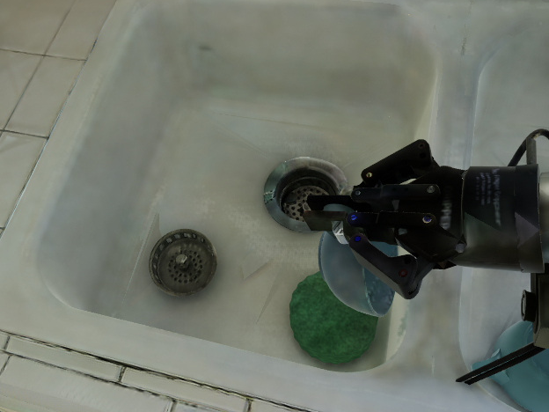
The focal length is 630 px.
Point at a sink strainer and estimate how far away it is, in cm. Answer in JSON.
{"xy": [177, 268], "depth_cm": 77.2}
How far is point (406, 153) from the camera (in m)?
0.506
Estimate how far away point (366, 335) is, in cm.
66.8
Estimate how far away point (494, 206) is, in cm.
42.4
